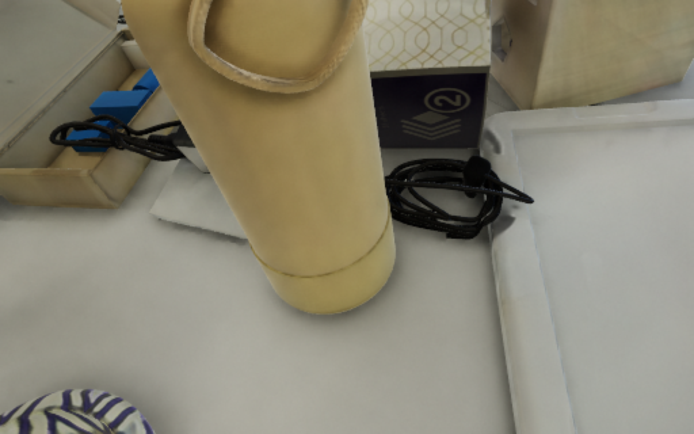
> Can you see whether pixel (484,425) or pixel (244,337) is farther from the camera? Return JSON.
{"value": "pixel (244,337)"}
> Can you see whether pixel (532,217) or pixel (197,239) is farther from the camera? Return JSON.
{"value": "pixel (197,239)"}
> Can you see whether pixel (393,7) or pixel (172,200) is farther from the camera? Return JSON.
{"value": "pixel (172,200)"}
